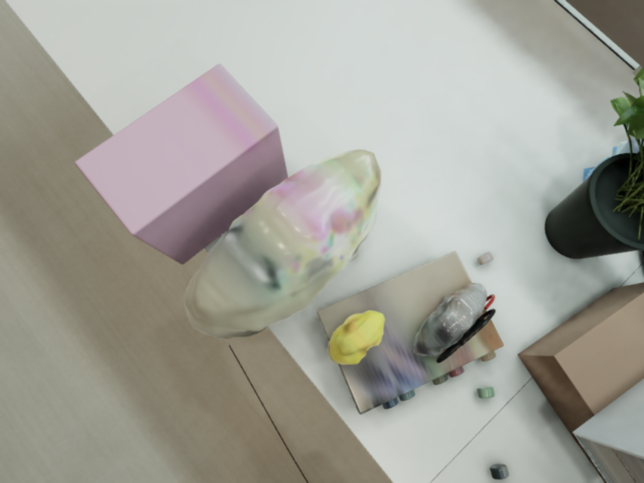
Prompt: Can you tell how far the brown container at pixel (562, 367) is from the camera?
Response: 45 centimeters

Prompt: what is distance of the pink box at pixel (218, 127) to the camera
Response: 45 centimeters

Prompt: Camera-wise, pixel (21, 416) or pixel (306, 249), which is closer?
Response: pixel (306, 249)

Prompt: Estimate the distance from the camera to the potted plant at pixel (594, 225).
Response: 46 centimeters

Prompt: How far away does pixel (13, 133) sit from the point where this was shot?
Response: 145 centimeters

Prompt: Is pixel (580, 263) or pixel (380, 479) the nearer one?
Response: pixel (580, 263)

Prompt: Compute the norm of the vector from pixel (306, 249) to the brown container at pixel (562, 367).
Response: 32 centimeters

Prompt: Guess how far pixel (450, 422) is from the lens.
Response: 52 centimeters

